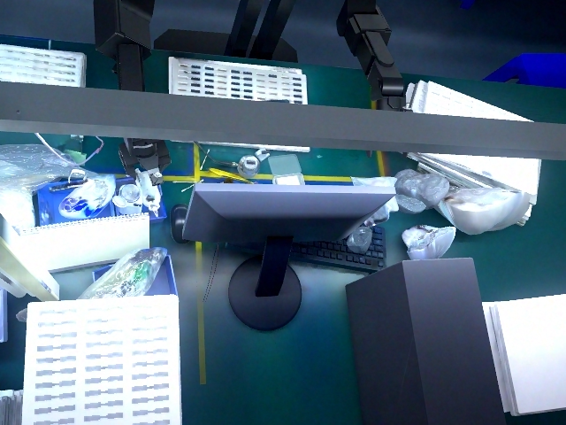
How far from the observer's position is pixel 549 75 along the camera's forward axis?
2.294 m

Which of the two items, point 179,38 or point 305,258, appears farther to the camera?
point 179,38

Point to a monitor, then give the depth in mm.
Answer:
(287, 210), 1084 mm

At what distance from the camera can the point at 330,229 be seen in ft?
3.952

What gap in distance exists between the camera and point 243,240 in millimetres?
1215

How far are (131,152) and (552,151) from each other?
0.847m

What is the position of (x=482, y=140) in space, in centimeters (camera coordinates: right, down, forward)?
(34.0, -12.3, 87.0)

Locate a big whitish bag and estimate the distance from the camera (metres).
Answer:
(500, 204), 1.399 metres

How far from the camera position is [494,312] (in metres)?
1.235

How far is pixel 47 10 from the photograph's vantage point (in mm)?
2226

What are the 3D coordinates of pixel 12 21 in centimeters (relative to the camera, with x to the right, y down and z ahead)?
(-114.9, -81.0, 216.8)

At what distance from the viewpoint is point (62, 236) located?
1.107m

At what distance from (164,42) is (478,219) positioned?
140.2cm

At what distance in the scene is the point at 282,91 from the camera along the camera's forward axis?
153.1 centimetres

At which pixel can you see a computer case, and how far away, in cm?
(436, 328), 109.5 cm

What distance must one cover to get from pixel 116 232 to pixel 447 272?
752 mm

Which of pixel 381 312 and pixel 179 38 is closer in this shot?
pixel 381 312

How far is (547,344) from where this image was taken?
1.235 metres

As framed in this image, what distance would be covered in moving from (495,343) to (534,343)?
89mm

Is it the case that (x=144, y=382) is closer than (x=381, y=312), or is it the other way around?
(x=144, y=382)
